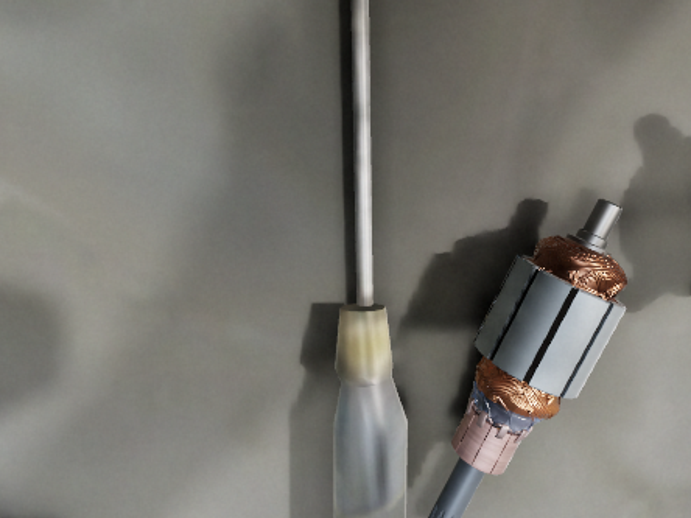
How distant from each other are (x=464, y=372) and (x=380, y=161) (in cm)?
8.3

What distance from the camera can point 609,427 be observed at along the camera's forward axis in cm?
20.0

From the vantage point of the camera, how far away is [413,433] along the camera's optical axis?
20.6 cm

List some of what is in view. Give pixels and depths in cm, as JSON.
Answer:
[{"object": "screwdriver", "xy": [364, 484], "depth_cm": 18.2}]

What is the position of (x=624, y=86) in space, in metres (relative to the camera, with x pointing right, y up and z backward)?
(0.093, 0.058, -0.175)

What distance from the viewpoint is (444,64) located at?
6.99 inches

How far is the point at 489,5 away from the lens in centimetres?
17.3

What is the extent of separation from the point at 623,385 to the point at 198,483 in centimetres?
16.5

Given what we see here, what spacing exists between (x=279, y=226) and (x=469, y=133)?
7.2cm

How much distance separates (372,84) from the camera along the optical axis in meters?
0.18

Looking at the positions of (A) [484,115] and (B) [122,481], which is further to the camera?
(B) [122,481]

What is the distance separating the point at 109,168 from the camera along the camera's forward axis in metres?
0.19

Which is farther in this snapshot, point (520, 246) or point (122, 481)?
point (122, 481)

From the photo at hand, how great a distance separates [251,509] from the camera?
0.22m

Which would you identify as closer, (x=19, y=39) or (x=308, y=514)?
(x=19, y=39)

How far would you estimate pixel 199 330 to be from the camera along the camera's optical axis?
203 mm

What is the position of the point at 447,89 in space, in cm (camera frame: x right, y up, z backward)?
(3.4, 5.6, -17.9)
